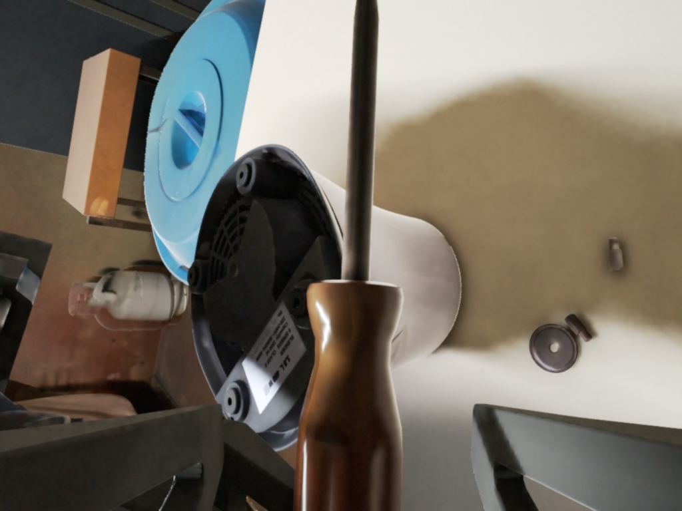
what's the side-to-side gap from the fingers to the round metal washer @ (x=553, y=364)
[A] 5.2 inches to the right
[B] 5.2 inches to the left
[A] 5.2 inches to the right
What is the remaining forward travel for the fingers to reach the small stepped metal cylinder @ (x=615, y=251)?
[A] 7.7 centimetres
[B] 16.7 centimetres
[B] 16.7 centimetres
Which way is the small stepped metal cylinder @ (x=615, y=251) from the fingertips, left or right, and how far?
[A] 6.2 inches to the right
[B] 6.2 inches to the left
[A] 6.2 inches to the right
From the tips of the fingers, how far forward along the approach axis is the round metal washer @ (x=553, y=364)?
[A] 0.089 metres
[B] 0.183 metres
[B] 0.183 metres
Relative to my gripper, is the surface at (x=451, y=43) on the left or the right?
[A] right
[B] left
[A] right
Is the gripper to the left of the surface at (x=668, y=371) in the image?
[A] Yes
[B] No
[A] Yes
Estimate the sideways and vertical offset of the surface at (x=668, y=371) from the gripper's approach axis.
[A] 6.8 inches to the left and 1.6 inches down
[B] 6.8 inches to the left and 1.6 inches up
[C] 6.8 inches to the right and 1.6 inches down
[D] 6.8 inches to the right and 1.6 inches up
[C] 6.8 inches to the right and 1.6 inches down
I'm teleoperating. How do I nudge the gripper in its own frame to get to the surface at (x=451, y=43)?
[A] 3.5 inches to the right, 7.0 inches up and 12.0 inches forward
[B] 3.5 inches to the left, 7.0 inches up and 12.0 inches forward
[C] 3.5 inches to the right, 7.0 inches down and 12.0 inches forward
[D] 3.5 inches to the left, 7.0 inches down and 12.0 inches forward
[A] 3.5 inches to the right, 7.0 inches up and 12.0 inches forward
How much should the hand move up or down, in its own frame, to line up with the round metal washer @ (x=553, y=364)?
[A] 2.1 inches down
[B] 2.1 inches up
[A] 2.1 inches down
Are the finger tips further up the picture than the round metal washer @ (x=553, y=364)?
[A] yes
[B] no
[B] no
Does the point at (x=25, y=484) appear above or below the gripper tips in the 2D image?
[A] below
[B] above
[A] below
